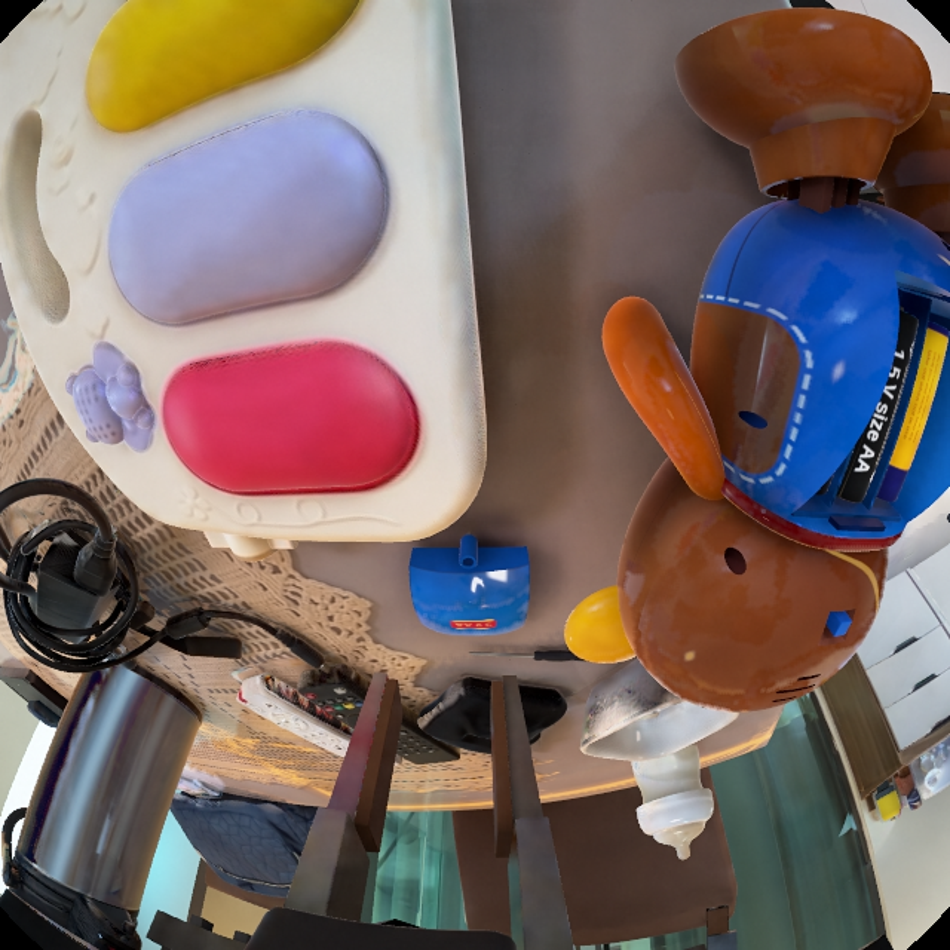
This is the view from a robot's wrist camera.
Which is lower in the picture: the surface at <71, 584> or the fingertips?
In the picture, the fingertips appear lower than the surface at <71, 584>.
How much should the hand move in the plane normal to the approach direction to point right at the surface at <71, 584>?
Move 0.208 metres left and 0.011 metres down.
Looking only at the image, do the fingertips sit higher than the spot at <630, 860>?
Yes.
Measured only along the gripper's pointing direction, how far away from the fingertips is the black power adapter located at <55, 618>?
Close to 0.058 metres.
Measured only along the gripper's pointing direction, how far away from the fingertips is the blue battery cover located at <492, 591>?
Close to 0.062 metres.
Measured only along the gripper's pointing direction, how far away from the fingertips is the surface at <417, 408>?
Close to 0.025 metres.
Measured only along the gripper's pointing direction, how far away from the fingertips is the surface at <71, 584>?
Close to 0.049 metres.
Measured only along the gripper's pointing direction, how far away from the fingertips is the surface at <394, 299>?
Close to 0.016 metres.
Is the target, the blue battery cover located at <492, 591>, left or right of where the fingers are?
Looks like right.
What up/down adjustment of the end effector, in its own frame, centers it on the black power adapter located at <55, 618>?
Shift 0.049 metres down.
